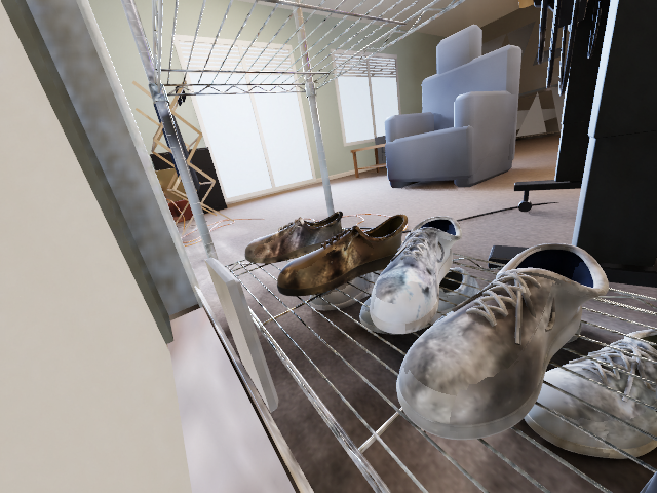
Distance of the pale grey shoe at pixel (460,381) from the lens in meters?
0.192
Distance of the brown shoe at pixel (307,274) from the lens in meters?
0.436
Distance of the spot at pixel (457,203) from the lens in meters?
1.469
